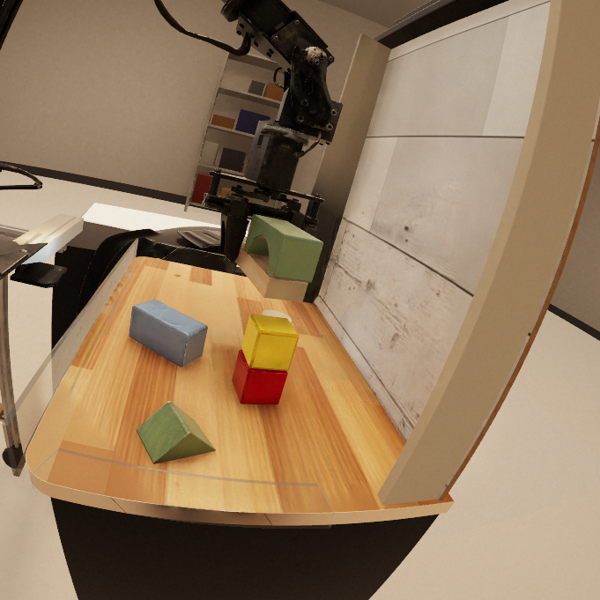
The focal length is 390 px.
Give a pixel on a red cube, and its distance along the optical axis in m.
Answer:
(251,386), 0.262 m

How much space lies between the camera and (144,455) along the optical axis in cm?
19.1

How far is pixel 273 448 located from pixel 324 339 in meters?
0.196

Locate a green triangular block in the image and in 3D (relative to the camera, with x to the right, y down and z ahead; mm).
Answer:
(183, 437), at (-62, 74, 193)

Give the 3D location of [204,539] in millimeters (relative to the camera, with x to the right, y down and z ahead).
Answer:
(-52, 134, 183)

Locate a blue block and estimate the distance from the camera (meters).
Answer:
[168, 328], 0.281 meters

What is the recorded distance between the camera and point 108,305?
1.114ft

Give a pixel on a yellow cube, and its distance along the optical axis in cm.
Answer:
(260, 340), 25.2 cm

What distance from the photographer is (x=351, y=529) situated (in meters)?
0.205

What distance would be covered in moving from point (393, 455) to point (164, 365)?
181 mm

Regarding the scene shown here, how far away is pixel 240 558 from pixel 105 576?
95 millimetres

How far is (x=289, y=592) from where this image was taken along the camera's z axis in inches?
8.93

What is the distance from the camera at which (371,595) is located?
258mm

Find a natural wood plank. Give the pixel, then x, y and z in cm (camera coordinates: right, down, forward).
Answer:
(258, 265), at (-2.9, -2.4, 26.5)

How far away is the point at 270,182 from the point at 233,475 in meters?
0.210

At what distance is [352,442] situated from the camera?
0.258m

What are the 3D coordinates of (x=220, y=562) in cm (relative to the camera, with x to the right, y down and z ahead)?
(-4.8, 16.0, 19.5)

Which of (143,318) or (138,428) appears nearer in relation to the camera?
(138,428)

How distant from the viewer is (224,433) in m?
0.232

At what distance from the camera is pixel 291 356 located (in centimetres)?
26.5

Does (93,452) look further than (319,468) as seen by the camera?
No

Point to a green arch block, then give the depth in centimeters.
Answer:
[303,251], 24.8 centimeters

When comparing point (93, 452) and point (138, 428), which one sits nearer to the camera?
point (93, 452)
